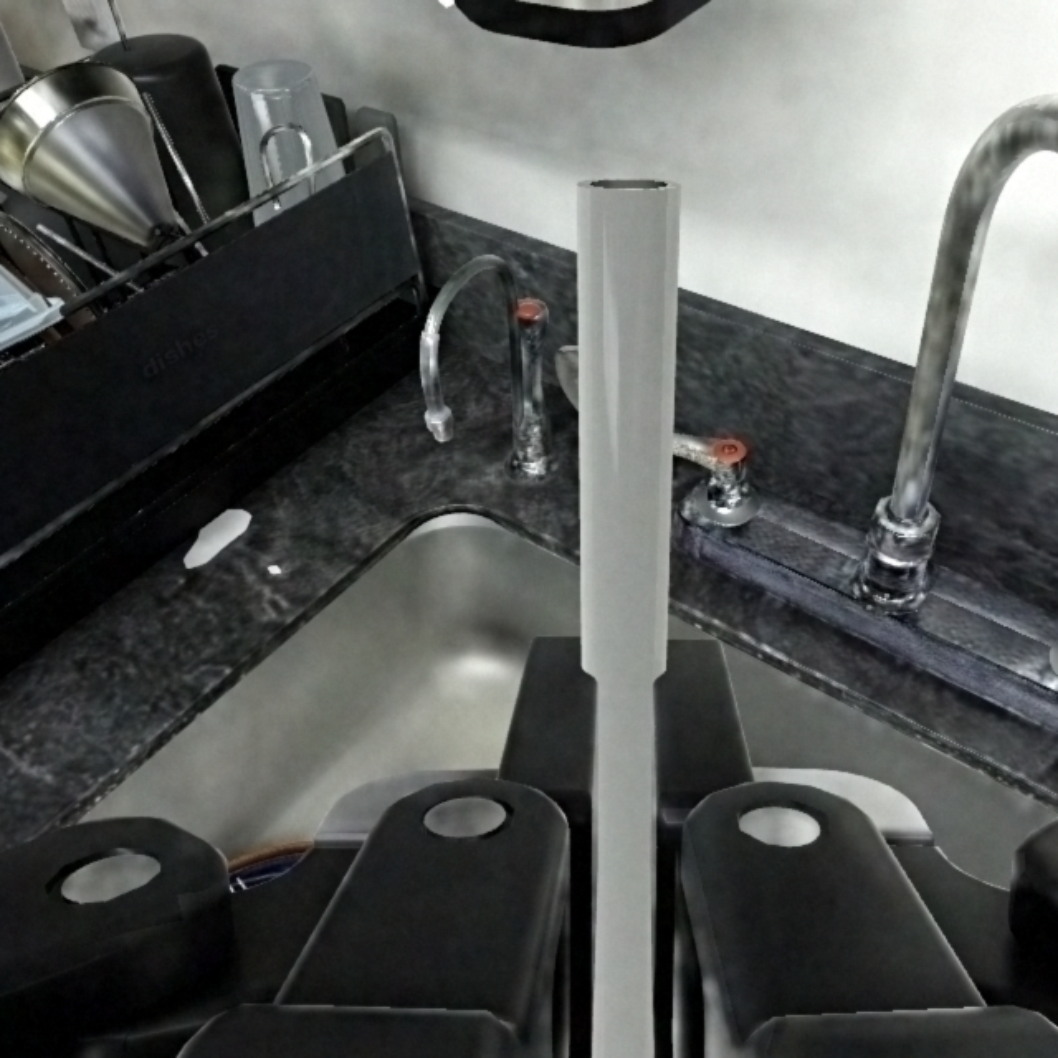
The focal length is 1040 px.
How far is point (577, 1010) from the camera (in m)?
0.073
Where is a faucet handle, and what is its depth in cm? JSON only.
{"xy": [718, 452], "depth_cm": 55.5}
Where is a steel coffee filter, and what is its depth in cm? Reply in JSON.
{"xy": [113, 166], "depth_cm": 53.6}
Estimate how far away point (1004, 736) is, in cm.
50.0
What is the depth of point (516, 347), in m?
0.590
